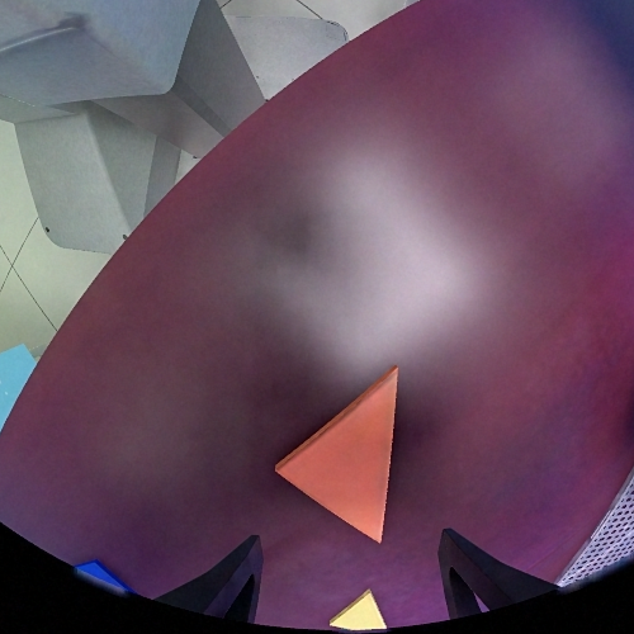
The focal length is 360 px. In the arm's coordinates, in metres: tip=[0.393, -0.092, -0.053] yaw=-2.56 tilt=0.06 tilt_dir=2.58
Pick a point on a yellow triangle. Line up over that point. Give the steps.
Yellow triangle: pixel (368, 609)
Spot straight below the gripper: (346, 487)
Error right in the picture ~ 0.015 m
Error up in the picture ~ -0.109 m
Picture right, in the arm's axes = (cos(yaw), sin(yaw)) = (cos(-2.56), sin(-2.56)) = (-0.836, -0.549)
Picture up, in the arm's axes = (-sin(yaw), cos(yaw)) = (0.549, -0.836)
Move = error right * picture right + error up * picture up = 0.015 * (-0.836, -0.549) + (-0.109) * (0.549, -0.836) = (-0.072, 0.083) m
Target = tip + move = (0.393, -0.092) + (-0.072, 0.083) = (0.321, -0.009) m
Distance to move = sqrt((-0.072)**2 + 0.083**2) = 0.110 m
Lined up before the move (within 0.02 m)? 0.110 >= 0.02, so no
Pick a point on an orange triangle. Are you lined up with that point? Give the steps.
Orange triangle: pixel (334, 459)
Spot straight below the gripper: (346, 487)
Error right in the picture ~ -0.005 m
Error up in the picture ~ 0.015 m
Picture right, in the arm's axes = (cos(yaw), sin(yaw)) = (cos(-2.56), sin(-2.56)) = (-0.836, -0.549)
Picture up, in the arm's axes = (-sin(yaw), cos(yaw)) = (0.549, -0.836)
Move = error right * picture right + error up * picture up = -0.005 * (-0.836, -0.549) + 0.015 * (0.549, -0.836) = (0.012, -0.010) m
Target = tip + move = (0.393, -0.092) + (0.012, -0.010) = (0.405, -0.102) m
Distance to move = sqrt(0.012**2 + (-0.010)**2) = 0.016 m
Lined up (within 0.02 m)? 0.016 < 0.02, so yes
